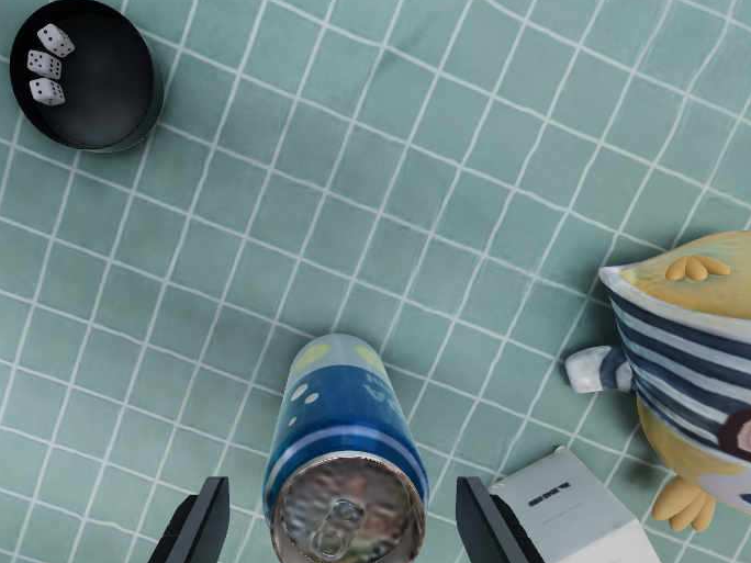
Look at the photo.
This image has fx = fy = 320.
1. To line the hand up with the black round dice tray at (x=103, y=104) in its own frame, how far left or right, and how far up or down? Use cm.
14.4 cm left / 17.5 cm up.
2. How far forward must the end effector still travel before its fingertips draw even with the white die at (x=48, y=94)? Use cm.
Approx. 7.9 cm.
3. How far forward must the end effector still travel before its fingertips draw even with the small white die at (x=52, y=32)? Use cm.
Approx. 7.9 cm.
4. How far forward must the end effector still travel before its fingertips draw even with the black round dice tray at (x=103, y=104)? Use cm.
Approx. 9.0 cm.
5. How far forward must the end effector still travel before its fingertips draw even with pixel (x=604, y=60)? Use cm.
Approx. 9.7 cm.
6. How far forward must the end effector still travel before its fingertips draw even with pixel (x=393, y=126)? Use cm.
Approx. 9.6 cm.
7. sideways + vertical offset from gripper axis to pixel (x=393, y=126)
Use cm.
3.5 cm right / 16.3 cm up.
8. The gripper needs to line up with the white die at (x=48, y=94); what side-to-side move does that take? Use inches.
6.6 in left.
